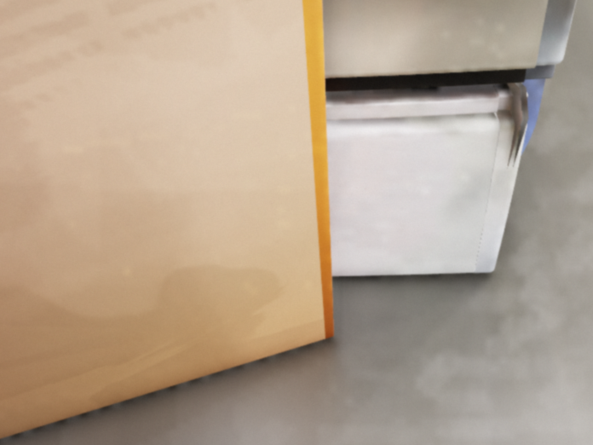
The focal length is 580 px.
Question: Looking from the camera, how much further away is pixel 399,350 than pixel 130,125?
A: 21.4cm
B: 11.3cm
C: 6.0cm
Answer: C

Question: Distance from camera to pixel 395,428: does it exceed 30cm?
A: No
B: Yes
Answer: A

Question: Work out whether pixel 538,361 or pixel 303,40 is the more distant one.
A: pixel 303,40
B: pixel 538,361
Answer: B

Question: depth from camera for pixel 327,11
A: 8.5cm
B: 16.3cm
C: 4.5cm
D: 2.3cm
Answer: A

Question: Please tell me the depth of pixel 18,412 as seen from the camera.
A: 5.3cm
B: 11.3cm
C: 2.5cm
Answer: B

